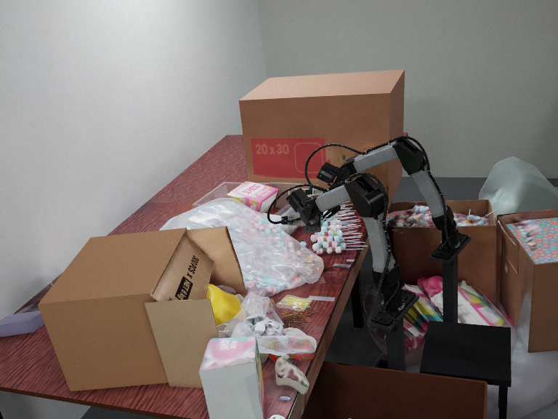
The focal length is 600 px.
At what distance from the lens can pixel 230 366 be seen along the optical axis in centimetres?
155.2

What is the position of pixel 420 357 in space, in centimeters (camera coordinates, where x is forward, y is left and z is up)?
(263.4, -62.5, -65.4)

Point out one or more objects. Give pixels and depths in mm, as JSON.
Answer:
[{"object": "cardboard box", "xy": [112, 314], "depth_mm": 1691}, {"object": "display box", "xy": [228, 377], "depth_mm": 1560}]

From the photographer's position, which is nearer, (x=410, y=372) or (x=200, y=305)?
(x=200, y=305)

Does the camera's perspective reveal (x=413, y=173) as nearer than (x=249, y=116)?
Yes

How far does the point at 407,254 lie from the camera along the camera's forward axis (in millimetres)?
2937

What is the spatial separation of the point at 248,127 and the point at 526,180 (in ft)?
5.252

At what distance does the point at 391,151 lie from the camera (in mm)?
2197

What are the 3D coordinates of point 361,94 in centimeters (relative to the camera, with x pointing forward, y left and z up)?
(255.9, -35.4, 49.5)

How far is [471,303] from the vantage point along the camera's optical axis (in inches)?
107.03

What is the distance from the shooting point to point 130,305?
5.499 ft

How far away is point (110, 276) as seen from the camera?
1.775 meters

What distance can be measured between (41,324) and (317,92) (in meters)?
1.494

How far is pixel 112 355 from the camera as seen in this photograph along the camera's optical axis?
175.5 cm

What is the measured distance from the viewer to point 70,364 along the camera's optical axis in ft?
5.813

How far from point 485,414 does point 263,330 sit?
70.9 cm

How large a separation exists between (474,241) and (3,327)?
80.97 inches

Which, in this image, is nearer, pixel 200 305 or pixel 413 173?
pixel 200 305
